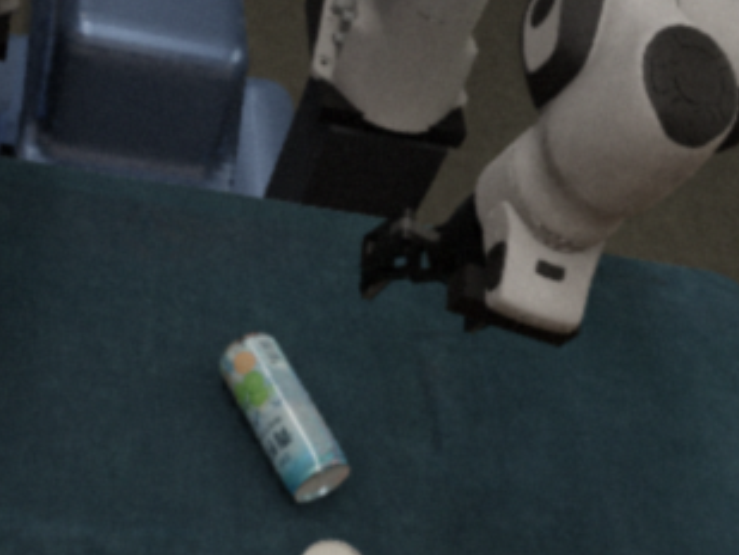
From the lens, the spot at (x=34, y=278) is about 113 centimetres away.
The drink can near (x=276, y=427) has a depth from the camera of 106 centimetres.
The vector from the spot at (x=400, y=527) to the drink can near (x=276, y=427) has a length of 14 centimetres.
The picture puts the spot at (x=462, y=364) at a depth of 124 centimetres.
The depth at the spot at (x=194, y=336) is 115 centimetres.
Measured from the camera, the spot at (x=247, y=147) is 186 centimetres away.
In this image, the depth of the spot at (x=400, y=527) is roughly 109 centimetres.
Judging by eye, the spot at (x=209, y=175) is 150 centimetres from the camera.
